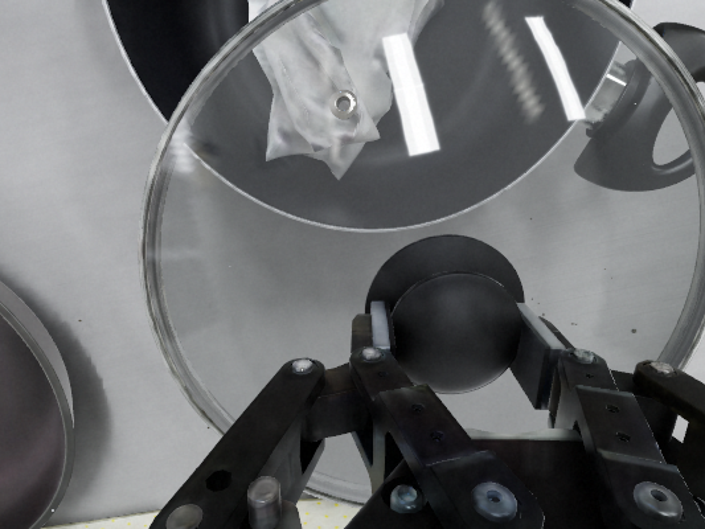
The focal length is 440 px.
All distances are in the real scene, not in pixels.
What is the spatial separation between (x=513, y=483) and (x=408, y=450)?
0.065 feet

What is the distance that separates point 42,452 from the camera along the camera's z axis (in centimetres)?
39.6

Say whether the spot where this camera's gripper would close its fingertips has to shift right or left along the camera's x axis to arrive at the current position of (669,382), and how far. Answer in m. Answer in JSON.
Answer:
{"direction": "right", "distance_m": 0.046}

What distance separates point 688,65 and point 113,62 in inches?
13.53

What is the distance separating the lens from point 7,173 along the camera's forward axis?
330 mm

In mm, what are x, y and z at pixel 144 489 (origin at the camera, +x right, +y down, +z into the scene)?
(-198, 216, 426)

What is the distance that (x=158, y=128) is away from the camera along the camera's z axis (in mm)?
320

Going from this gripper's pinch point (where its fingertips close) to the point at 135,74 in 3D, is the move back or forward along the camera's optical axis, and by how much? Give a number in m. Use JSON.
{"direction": "forward", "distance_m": 0.040}

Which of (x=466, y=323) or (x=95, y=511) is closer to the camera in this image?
(x=466, y=323)

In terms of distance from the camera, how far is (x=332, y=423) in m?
0.115

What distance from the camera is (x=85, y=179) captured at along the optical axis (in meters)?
0.331

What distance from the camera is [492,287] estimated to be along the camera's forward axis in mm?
140

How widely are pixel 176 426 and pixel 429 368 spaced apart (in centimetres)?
33.8

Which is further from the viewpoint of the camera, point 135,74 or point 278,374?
point 135,74

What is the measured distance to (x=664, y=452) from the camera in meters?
0.112

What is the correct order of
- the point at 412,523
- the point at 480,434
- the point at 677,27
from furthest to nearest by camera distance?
1. the point at 677,27
2. the point at 480,434
3. the point at 412,523

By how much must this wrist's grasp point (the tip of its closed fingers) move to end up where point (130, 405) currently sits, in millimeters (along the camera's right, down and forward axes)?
(-231, 102, 227)

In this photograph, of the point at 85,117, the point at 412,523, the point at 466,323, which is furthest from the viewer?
the point at 85,117

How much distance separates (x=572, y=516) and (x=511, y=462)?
1.4cm

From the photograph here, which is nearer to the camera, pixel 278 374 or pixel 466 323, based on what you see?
pixel 278 374

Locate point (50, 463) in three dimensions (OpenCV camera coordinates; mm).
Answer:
(-260, 172, 388)

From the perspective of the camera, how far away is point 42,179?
13.04 inches

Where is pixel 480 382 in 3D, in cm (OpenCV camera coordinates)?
(4.4, 4.0, 14.8)

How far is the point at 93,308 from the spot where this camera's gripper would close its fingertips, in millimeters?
315

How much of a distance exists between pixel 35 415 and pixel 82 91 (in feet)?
0.903

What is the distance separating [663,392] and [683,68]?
121 millimetres

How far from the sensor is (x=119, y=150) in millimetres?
325
